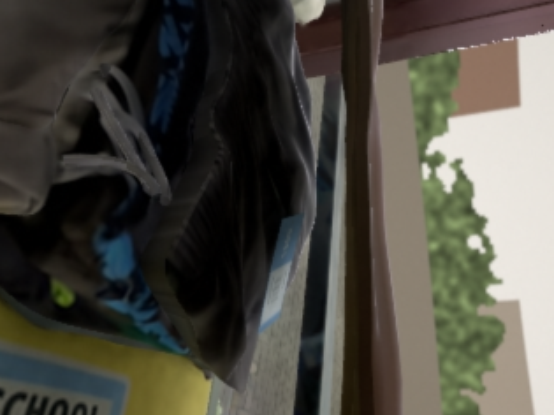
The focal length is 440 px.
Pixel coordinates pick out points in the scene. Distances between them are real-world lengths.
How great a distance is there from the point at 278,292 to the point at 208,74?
181mm

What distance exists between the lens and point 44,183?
222mm

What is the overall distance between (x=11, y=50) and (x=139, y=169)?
78 mm

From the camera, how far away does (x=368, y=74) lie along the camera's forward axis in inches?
4.99

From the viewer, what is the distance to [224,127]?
25.8 cm

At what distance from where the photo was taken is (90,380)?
0.286 m

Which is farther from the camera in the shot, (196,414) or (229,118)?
(196,414)

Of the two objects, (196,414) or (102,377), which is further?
(196,414)

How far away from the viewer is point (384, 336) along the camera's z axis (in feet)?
0.340

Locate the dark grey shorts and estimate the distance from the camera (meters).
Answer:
[210, 255], 0.219 meters

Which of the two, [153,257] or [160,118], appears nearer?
[153,257]

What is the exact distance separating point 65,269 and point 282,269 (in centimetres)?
17.6

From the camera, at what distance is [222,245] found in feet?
0.769

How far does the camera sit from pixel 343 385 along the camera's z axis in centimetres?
18.1

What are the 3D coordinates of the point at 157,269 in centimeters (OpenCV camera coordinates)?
(-5.3, 3.1, 21.6)

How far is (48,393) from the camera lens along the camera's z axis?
0.856ft

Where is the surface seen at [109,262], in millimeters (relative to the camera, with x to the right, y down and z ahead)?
(-80, 29, 234)

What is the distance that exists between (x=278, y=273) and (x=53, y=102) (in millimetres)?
201

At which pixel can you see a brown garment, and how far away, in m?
(364, 336), 0.092 m
